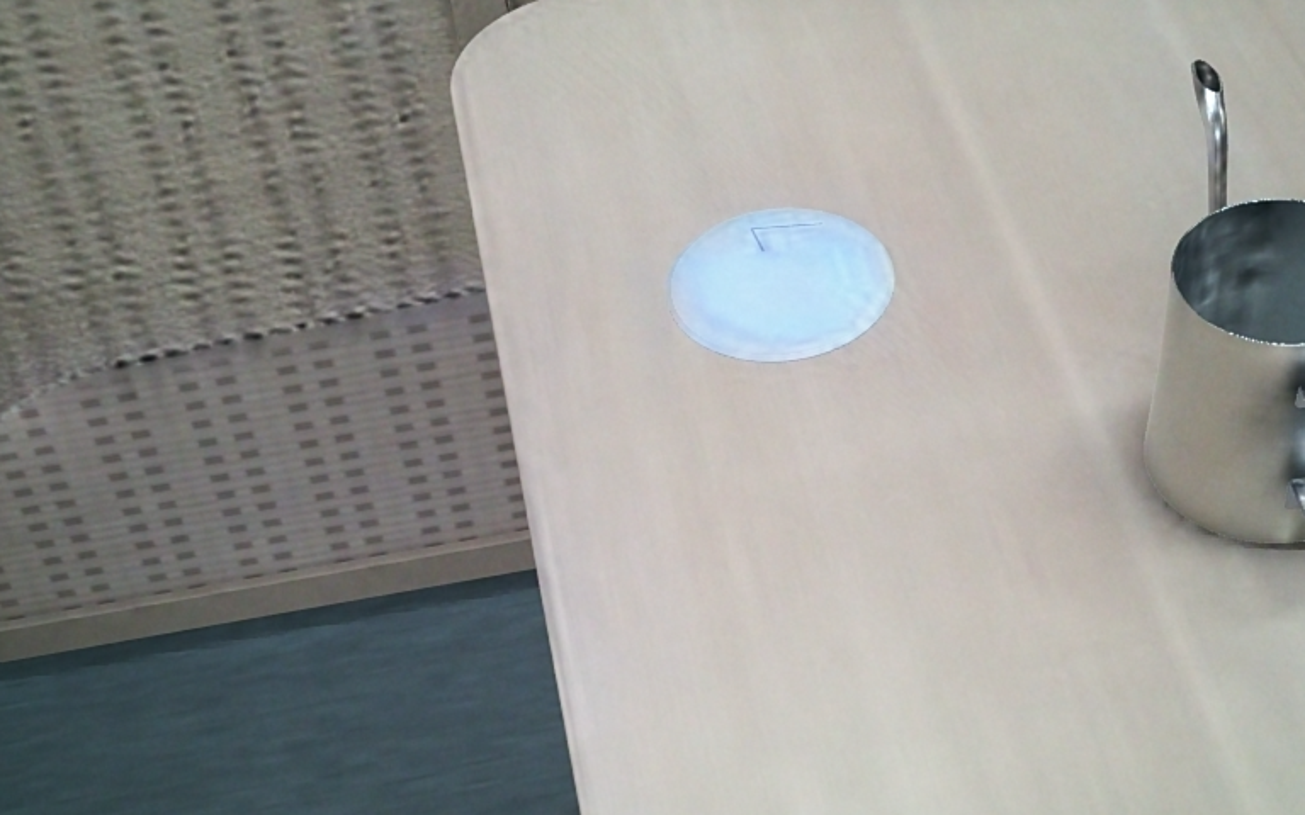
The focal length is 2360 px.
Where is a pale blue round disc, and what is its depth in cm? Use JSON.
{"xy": [767, 287], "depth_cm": 80.8}
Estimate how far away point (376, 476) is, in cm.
159.9
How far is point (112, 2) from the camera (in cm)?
131.7
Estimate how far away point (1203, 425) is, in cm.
68.7
